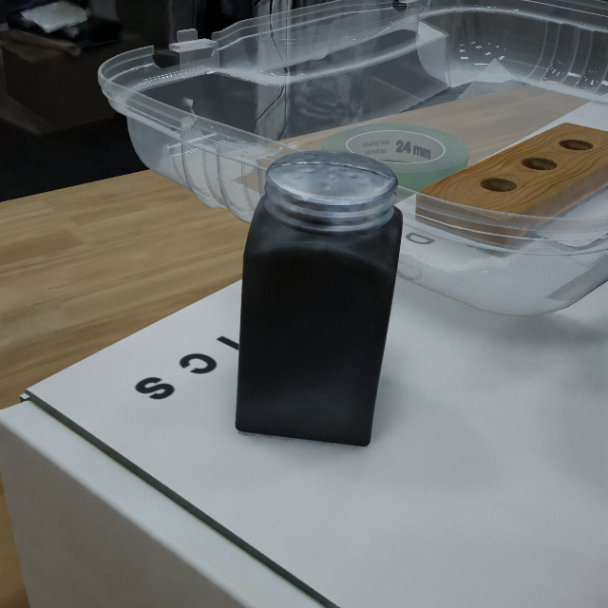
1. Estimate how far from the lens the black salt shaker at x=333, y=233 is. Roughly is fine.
0.19 meters
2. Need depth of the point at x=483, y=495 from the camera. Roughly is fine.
0.21 meters
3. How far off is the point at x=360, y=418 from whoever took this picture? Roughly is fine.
0.22 meters
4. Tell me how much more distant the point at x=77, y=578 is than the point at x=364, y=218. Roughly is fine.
0.04 meters
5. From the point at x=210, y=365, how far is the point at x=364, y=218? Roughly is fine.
0.08 meters
